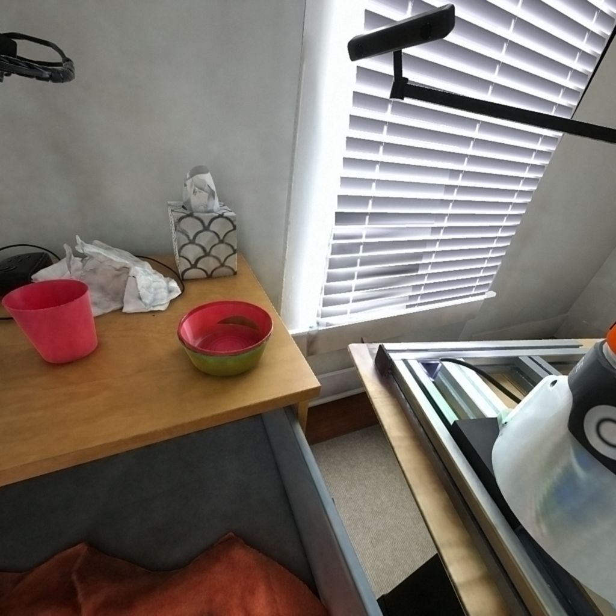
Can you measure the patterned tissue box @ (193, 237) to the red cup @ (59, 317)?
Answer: Roughly 266 millimeters
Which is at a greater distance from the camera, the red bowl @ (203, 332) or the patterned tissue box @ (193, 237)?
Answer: The patterned tissue box
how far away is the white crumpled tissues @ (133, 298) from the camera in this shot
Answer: Roughly 454 millimeters
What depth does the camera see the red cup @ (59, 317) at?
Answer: Roughly 306 millimeters
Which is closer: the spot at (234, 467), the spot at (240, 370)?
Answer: The spot at (240, 370)
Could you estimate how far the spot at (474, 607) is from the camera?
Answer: Roughly 219 millimeters
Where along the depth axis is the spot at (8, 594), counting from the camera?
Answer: Roughly 314 millimeters
